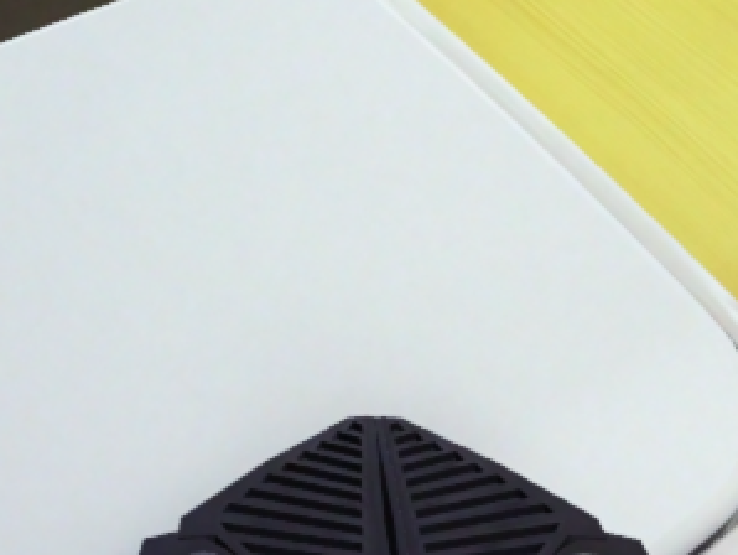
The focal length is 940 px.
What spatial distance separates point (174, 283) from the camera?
20.1 cm

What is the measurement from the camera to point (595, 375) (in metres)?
0.193

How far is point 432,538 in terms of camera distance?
0.111m

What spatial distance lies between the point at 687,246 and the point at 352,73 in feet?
1.372

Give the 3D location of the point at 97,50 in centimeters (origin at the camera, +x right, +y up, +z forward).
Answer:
(-7.0, 5.8, 24.3)

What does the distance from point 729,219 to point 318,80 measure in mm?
453

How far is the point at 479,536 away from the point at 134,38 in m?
0.180

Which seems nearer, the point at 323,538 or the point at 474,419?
the point at 323,538

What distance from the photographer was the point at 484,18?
2.399 feet

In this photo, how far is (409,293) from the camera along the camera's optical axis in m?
0.203

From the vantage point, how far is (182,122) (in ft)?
0.753

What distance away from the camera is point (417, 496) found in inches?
4.85

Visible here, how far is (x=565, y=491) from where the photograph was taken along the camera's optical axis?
0.586 feet

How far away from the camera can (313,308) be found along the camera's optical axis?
0.652ft

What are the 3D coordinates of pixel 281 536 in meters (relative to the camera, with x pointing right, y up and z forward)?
(-0.011, -0.032, 0.112)

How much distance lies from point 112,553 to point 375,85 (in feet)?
0.438

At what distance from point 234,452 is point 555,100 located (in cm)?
55.1

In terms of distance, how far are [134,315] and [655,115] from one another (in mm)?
555

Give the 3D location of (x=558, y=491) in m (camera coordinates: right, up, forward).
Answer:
(0.036, -0.041, 0.178)
